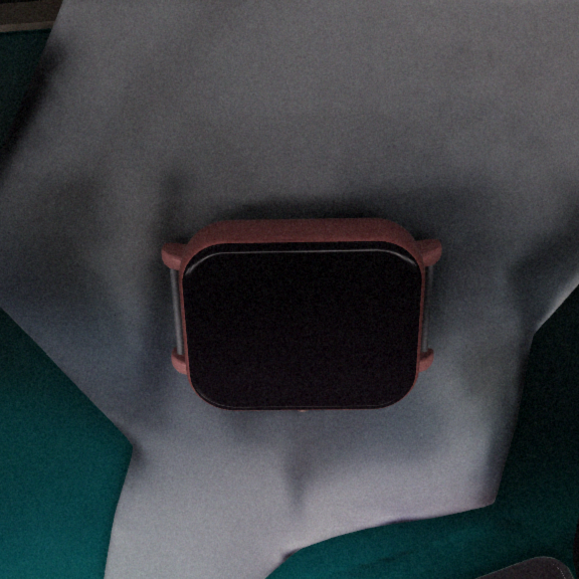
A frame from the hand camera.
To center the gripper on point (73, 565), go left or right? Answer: left
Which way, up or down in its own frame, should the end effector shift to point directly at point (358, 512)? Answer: down
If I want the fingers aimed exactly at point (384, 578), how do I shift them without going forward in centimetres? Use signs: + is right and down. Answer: (3.0, 8.8)
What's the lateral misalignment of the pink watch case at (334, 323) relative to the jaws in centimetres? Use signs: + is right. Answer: 1.2
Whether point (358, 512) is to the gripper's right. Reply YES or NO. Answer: YES
